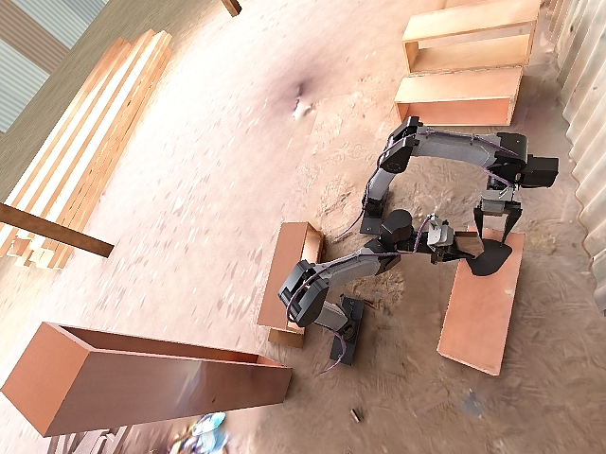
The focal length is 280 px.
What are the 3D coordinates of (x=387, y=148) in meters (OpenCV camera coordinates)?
(0.224, -0.209, 0.748)

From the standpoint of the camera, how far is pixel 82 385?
15.69 inches

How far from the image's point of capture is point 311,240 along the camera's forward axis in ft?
3.751

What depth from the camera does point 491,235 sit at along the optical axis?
2.461 feet

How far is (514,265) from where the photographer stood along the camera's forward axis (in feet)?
2.294

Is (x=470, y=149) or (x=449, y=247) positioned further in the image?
(x=449, y=247)

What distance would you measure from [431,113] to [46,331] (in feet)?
4.444

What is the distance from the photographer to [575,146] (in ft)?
2.780

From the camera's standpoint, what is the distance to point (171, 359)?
526mm

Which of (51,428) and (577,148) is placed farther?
(577,148)

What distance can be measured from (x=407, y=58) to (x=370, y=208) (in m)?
0.613

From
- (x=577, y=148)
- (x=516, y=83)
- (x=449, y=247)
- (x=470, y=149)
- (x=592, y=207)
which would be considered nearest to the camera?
(x=470, y=149)

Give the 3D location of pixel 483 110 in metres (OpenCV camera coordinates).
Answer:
(0.685, -0.444, 1.075)

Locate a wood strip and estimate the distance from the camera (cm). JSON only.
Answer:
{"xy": [470, 243], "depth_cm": 66.1}

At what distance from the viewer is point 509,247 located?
719 mm

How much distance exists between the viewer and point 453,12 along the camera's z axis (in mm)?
979

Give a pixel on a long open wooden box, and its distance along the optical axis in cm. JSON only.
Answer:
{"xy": [76, 386], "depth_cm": 39.1}

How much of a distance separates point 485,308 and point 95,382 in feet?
2.613

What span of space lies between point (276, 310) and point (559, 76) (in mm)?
1270
